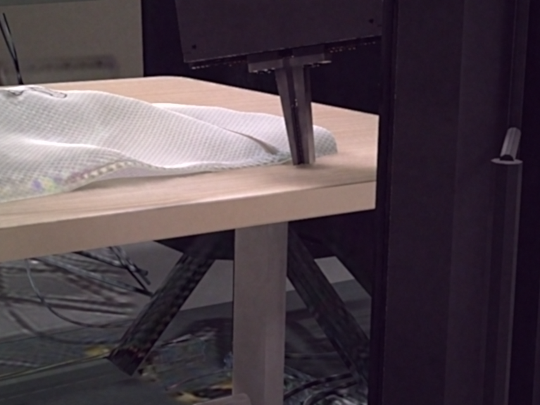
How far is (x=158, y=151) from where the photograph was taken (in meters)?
1.103

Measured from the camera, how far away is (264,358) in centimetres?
136.4

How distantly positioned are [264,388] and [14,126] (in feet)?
1.364

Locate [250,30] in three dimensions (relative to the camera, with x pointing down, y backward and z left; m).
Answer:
(-0.129, -1.064, 0.015)

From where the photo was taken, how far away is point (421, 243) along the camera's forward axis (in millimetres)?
518

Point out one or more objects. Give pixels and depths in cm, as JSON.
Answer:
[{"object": "white cloth", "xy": [39, 148], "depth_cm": 102.2}]

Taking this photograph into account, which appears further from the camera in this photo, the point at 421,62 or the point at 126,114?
the point at 126,114

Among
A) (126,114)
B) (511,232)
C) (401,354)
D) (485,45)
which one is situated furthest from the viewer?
(126,114)

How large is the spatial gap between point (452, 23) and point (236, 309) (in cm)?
91.5

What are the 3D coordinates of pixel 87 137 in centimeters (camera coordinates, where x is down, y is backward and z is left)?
(-5.1, -111.1, 14.3)

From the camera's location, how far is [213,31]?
3.512 feet

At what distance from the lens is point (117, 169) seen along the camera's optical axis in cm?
99.7

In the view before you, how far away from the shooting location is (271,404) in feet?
4.512

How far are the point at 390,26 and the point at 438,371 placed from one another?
0.128m

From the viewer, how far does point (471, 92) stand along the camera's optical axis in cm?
49.8

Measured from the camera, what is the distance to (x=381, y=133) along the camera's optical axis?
1.740 feet

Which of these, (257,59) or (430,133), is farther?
(257,59)

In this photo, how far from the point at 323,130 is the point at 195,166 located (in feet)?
0.483
